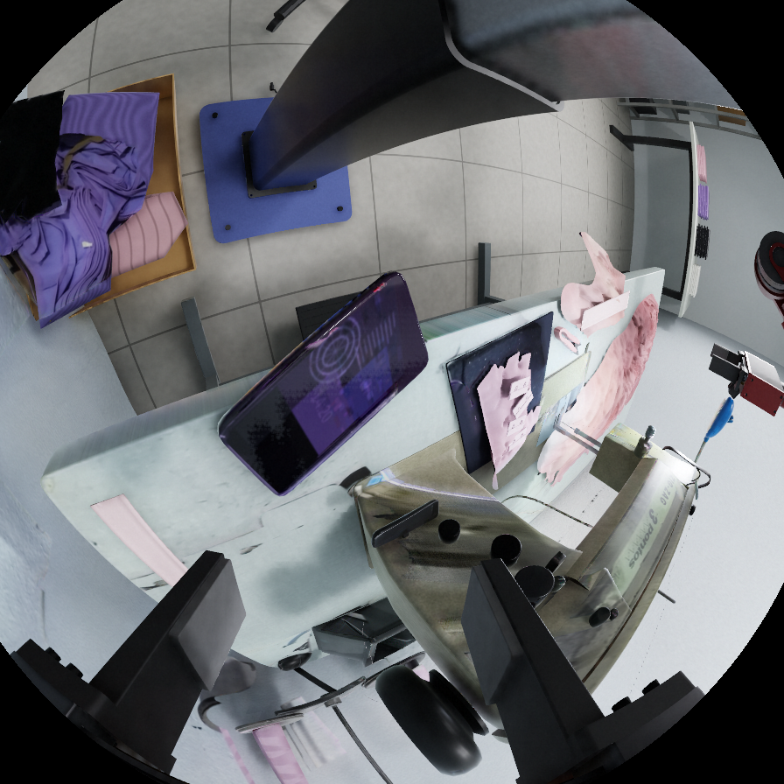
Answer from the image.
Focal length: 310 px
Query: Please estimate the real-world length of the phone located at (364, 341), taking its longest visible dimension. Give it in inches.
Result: 6.1
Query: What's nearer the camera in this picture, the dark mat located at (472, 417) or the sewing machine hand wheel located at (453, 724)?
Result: sewing machine hand wheel
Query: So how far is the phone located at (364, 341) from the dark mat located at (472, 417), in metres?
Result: 0.168
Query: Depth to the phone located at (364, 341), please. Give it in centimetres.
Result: 20.1
